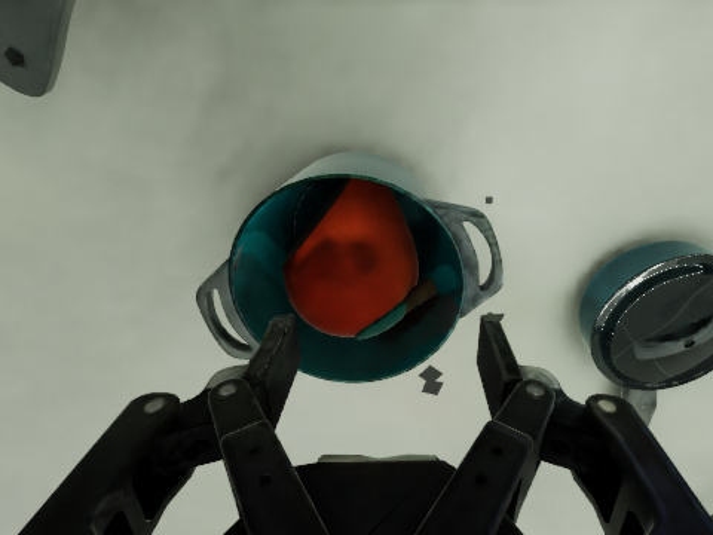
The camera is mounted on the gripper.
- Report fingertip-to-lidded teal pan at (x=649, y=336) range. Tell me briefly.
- Roughly 19.9 centimeters.
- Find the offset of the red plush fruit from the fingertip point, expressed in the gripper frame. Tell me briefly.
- 2.0 centimeters to the left, 1.4 centimeters up and 3.5 centimeters forward.
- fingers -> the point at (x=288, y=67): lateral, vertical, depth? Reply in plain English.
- To get to the point at (x=288, y=67): 5.8 centimeters to the left, 10.4 centimeters up and 10.3 centimeters forward.
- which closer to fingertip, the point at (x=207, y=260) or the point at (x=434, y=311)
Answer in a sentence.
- I'd say the point at (x=434, y=311).
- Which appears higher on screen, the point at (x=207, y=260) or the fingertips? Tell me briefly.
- In the photo, the point at (x=207, y=260) appears higher than the fingertips.
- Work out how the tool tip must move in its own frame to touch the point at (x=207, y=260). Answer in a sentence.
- The fingertips will meet the point at (x=207, y=260) after a gripper-frame move of 13.0 centimeters to the left, 1.5 centimeters down and 10.3 centimeters forward.
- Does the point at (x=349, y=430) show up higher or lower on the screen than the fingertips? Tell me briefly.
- The point at (x=349, y=430) is lower in the photo.
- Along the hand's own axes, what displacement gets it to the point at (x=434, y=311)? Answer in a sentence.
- Measured from the fingertips in the tool frame, the point at (x=434, y=311) lies 2.4 centimeters to the right, 2.5 centimeters down and 5.4 centimeters forward.
